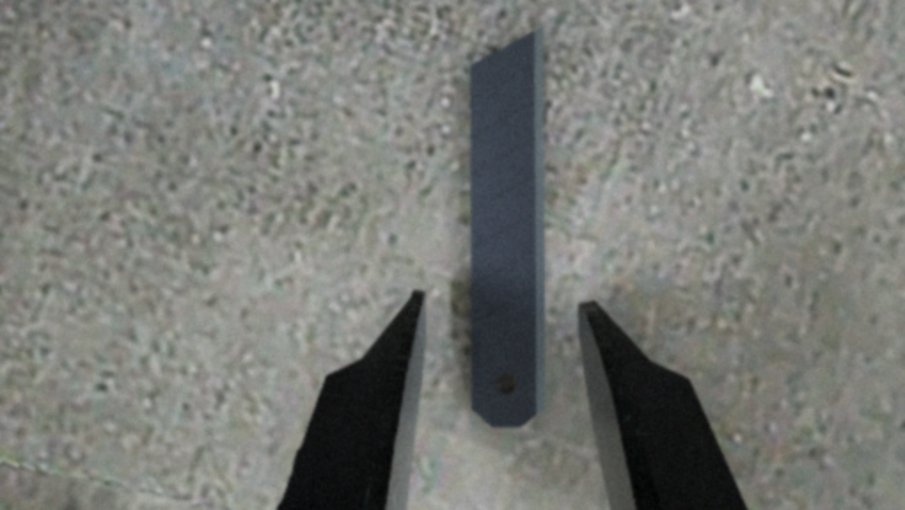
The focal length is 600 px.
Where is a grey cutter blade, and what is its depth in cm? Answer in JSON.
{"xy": [519, 68], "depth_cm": 14.8}
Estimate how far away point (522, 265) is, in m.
0.146
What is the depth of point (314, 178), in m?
0.149
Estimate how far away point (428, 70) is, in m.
0.150
